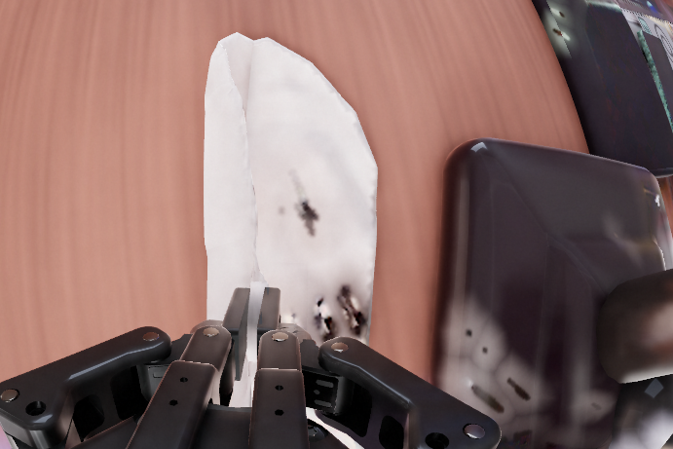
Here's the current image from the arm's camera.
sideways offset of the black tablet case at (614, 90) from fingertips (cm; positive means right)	+35.8
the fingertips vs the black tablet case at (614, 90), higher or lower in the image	lower
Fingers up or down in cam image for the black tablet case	up
